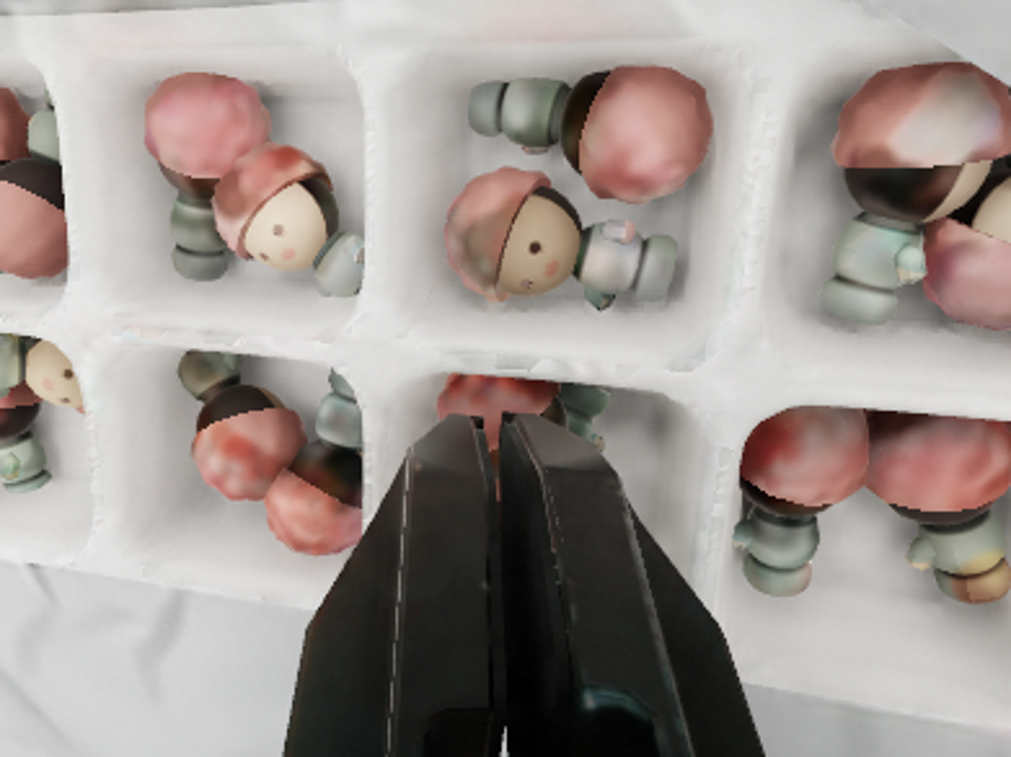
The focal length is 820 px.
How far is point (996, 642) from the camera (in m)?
0.112
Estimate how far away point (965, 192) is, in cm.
9.9
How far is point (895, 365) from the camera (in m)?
0.101
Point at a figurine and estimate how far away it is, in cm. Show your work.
Location: (934, 153)
Opposite edges: (833, 139), (942, 216)
Size in the image = √((942 − 833)² + (216 − 139)²) = 133 px
True size ≈ 1.6 cm
Depth = focal length × true size ÷ size in the image = 820 × 1.6 ÷ 133 = 9.9 cm
